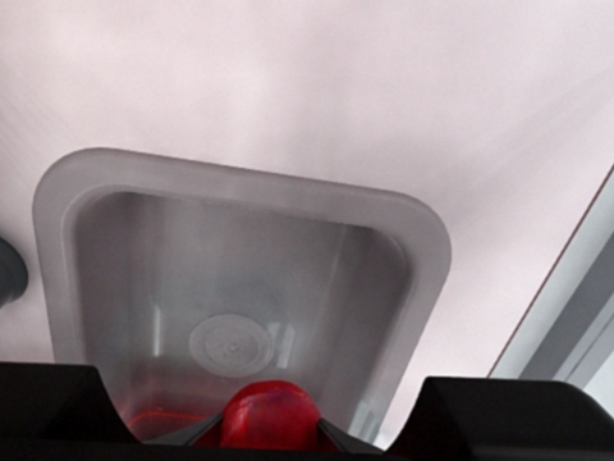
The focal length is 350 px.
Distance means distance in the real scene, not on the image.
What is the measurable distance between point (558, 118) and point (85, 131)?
17.5cm

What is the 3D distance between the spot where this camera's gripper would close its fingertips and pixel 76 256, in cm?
11.0

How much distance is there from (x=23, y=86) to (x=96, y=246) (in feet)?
0.25

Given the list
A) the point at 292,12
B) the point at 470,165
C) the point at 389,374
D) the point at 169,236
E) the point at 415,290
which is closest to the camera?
the point at 292,12

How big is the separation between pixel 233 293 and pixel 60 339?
0.10 m

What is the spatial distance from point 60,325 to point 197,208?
0.308 ft

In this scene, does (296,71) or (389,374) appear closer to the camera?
(296,71)

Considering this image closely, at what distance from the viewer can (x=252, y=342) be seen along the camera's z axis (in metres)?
0.26

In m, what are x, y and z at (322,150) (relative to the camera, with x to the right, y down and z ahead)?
(0.006, -0.031, 0.137)

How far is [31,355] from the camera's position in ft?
0.56

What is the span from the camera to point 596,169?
5.92 inches

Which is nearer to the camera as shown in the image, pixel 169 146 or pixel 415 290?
pixel 169 146

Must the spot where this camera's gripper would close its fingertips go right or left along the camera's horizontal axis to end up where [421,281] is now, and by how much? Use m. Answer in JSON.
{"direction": "right", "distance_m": 0.066}

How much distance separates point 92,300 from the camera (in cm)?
16.9

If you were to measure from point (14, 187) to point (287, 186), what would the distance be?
11.2 centimetres

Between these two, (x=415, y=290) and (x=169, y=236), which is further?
(x=169, y=236)

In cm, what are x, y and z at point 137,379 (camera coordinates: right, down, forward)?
(-12.9, 11.3, 25.5)

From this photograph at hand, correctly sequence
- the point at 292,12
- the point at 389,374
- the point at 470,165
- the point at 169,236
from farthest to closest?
the point at 169,236 > the point at 389,374 > the point at 470,165 > the point at 292,12

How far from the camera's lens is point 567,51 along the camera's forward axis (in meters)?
0.13

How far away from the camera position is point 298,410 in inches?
5.02

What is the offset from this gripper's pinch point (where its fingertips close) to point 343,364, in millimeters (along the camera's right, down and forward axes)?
(39, 6, 85)

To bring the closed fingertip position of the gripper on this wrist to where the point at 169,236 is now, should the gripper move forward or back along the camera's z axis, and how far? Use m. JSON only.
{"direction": "forward", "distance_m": 0.071}

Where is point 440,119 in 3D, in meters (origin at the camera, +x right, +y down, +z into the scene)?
(0.048, -0.041, 0.136)

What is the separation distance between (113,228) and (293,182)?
107mm

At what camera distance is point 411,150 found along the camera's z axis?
140mm

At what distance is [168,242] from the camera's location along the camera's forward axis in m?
0.22

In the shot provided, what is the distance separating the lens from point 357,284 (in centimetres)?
22.0
